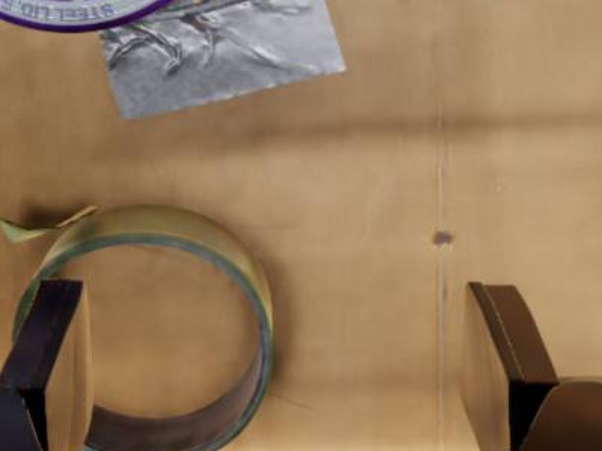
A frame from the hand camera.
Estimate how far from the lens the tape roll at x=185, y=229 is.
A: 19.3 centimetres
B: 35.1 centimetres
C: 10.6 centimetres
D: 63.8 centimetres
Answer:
B: 35.1 centimetres
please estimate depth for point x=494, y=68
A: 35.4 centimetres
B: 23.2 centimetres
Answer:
A: 35.4 centimetres
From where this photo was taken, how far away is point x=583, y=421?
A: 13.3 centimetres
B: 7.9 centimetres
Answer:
A: 13.3 centimetres
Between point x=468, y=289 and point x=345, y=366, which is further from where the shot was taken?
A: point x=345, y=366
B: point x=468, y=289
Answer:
A: point x=345, y=366
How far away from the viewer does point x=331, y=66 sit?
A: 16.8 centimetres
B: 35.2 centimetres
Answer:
B: 35.2 centimetres
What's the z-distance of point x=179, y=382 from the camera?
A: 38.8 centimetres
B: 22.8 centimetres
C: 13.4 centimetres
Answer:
A: 38.8 centimetres
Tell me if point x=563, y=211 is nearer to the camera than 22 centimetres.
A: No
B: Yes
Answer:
A: No
